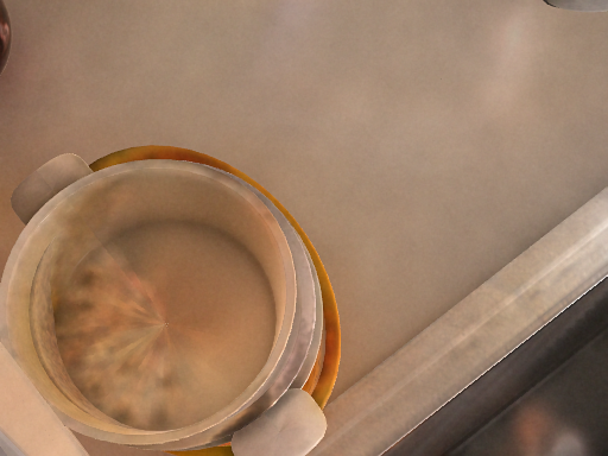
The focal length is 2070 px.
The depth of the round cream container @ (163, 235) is 1.43m.
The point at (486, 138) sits 1.54m from the camera.
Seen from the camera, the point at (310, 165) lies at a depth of 1.54m.
